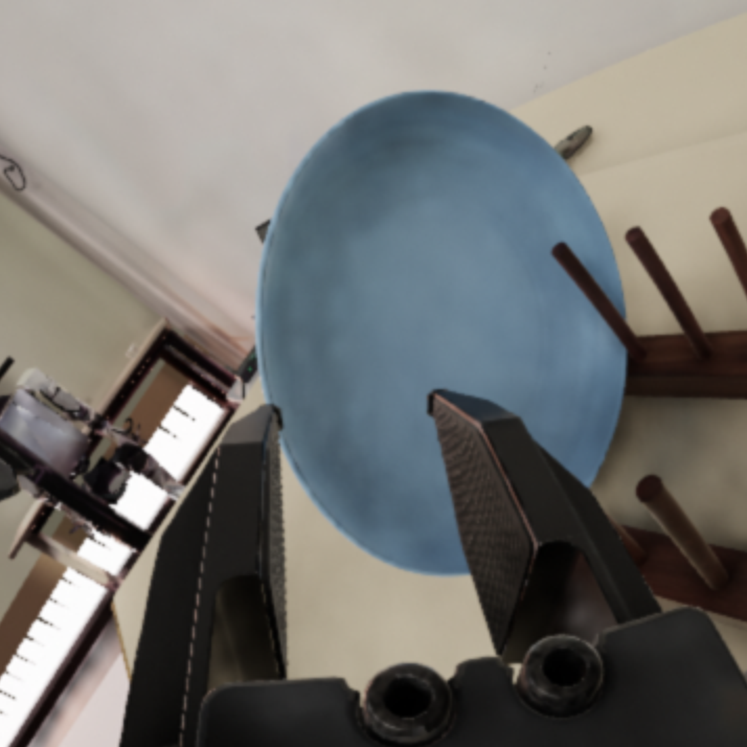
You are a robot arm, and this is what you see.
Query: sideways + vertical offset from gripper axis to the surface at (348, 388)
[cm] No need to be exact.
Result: Go 1 centimetre right and 4 centimetres down.
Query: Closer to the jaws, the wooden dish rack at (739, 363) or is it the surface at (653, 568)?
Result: The surface at (653, 568) sits closer.
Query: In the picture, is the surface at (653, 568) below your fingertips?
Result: Yes.
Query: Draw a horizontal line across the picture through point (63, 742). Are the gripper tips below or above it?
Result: In the picture, the gripper tips are above point (63, 742).
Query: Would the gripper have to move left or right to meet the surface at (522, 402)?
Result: I'd say right.
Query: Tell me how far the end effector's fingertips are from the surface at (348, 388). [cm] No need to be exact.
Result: The gap is 9 centimetres.
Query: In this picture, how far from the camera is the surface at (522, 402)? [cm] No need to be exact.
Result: Looks like 24 centimetres.
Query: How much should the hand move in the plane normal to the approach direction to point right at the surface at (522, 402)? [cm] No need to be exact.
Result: You'd move 9 centimetres right and 6 centimetres down.
